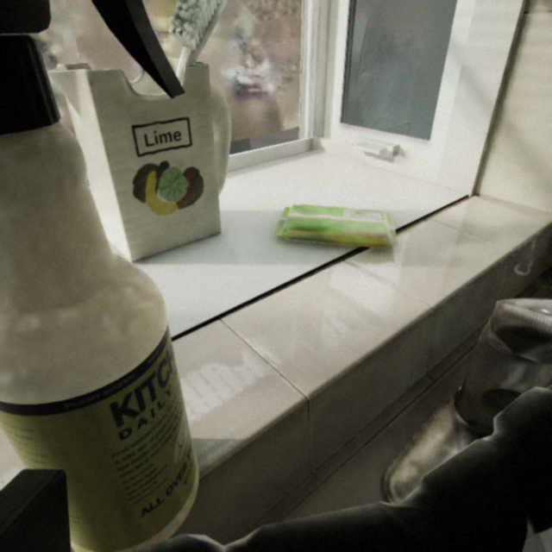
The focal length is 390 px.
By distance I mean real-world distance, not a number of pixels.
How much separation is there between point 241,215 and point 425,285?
244 mm

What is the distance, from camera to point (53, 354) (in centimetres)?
11.7

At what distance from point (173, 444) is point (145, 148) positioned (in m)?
0.279

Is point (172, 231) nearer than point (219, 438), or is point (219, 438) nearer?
point (219, 438)

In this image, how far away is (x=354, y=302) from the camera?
35.2 cm

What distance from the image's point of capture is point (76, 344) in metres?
0.119

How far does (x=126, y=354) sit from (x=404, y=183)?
55.9 cm

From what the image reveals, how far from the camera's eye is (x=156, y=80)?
9.3 cm

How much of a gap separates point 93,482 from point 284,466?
0.523ft

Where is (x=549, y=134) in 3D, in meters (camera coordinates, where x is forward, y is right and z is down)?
(0.471, 0.328, -0.170)

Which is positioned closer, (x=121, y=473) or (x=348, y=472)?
(x=121, y=473)

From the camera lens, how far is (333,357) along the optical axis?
0.967 feet

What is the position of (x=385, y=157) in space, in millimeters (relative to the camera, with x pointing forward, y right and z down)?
(652, 181, -197)

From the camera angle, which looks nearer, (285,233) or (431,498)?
(431,498)

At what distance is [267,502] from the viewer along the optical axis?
278 millimetres

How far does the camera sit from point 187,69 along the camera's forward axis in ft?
1.162

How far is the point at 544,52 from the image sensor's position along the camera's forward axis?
44.7cm

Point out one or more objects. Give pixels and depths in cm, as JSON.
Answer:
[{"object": "green packet", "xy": [316, 221], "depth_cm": 44.8}]
